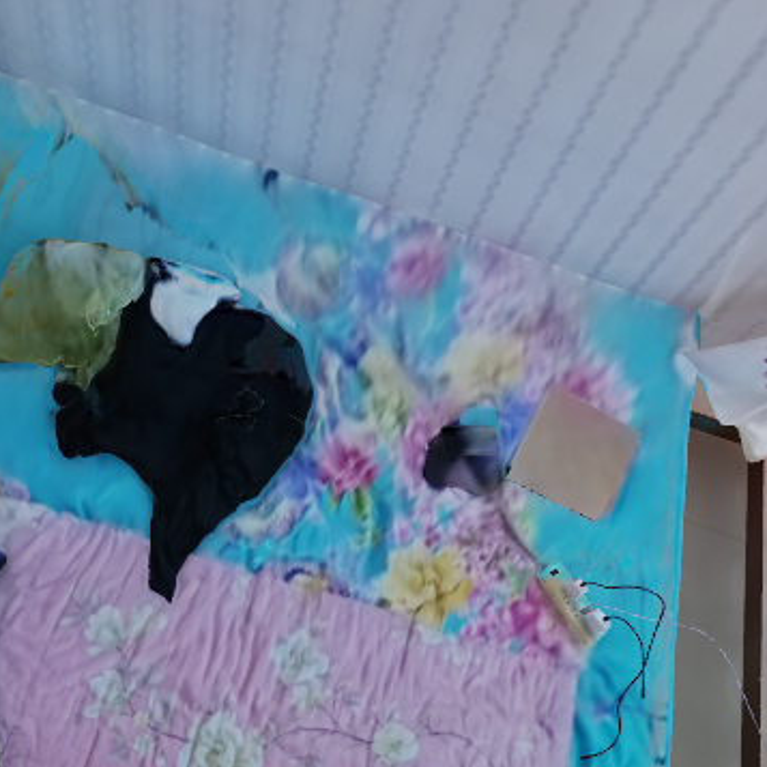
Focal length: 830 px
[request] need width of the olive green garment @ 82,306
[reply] 0.9 ft.
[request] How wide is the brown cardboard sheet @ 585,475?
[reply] 0.8 ft.
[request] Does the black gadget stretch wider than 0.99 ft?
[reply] No.
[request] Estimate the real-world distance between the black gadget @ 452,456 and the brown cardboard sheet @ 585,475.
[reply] 1.1 ft.
